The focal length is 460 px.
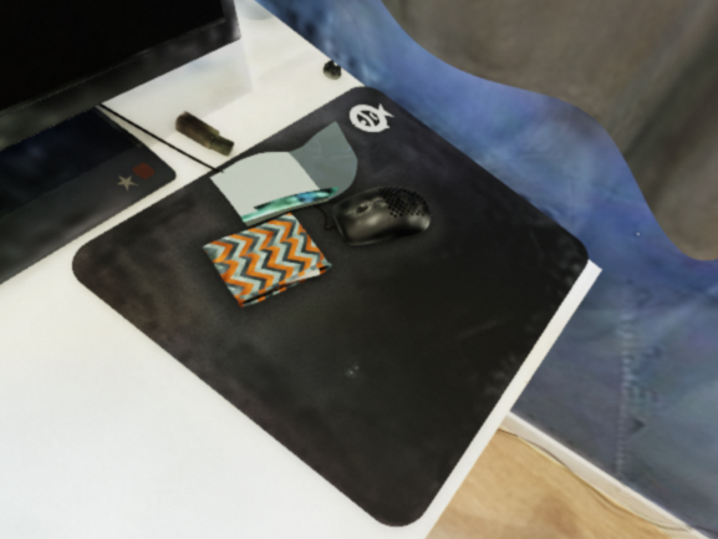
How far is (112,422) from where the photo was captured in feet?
1.361

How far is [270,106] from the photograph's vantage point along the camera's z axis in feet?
2.152

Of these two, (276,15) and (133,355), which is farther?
(276,15)

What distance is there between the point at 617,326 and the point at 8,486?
32.01 inches

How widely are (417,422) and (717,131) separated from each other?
0.391 meters

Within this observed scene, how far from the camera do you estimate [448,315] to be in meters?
0.510

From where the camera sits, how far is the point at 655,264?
63.5 centimetres

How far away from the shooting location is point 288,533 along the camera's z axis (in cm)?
37.5

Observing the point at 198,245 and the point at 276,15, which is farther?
the point at 276,15

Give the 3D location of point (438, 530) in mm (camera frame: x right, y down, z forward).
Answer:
(195, 639, 1028)

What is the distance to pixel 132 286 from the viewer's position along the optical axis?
485mm

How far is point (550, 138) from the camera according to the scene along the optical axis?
62.6 cm

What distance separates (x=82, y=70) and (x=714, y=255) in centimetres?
62.6

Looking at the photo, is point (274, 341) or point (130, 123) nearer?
point (274, 341)

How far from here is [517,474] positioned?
1121 millimetres

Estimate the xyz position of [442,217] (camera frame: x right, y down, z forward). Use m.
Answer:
(0.112, -0.061, 0.591)

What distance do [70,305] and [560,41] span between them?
0.543 metres
